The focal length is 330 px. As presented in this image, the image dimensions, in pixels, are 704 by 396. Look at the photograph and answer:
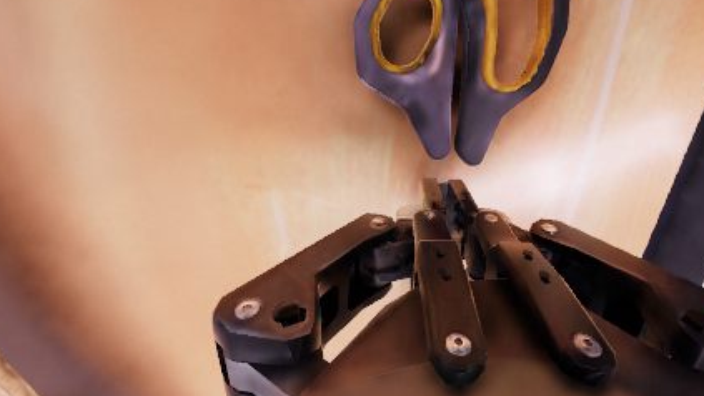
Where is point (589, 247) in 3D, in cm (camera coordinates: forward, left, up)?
(9.4, -7.6, -1.5)

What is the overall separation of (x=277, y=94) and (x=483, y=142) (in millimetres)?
97

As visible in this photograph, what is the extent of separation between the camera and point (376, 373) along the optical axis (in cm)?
6.6

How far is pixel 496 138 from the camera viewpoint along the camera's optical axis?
0.509 feet

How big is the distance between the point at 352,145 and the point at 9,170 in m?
0.162

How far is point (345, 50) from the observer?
0.146 m

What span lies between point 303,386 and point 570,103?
161 mm

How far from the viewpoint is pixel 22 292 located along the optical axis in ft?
0.720

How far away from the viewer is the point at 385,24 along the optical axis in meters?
0.139

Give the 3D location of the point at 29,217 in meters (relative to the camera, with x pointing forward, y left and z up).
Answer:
(0.198, 0.156, -0.007)

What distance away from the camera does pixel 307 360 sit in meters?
0.077

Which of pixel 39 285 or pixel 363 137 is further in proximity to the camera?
pixel 39 285

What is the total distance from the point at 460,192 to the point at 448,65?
0.053 m

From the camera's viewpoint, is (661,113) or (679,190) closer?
(661,113)

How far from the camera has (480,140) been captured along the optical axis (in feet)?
0.443

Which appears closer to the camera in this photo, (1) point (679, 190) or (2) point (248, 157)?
(2) point (248, 157)

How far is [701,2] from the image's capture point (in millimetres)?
117
